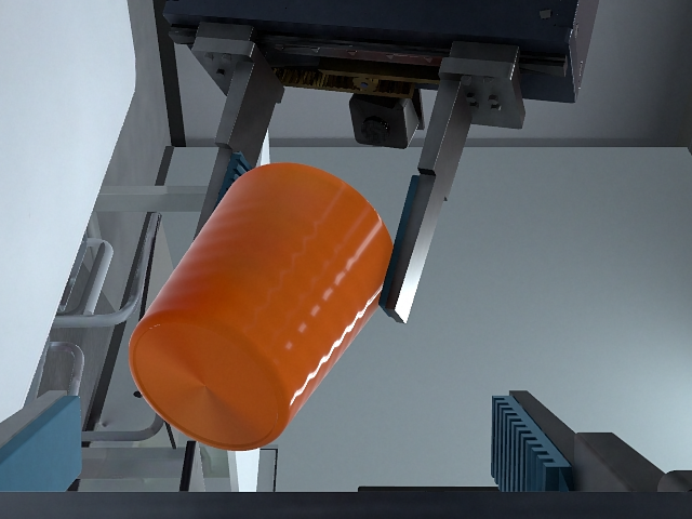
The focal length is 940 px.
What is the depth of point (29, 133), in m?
0.754
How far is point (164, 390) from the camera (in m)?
0.292
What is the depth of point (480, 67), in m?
0.325
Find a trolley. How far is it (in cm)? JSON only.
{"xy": [159, 273], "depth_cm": 165.7}
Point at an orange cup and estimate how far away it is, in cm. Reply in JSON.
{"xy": [258, 328], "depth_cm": 26.9}
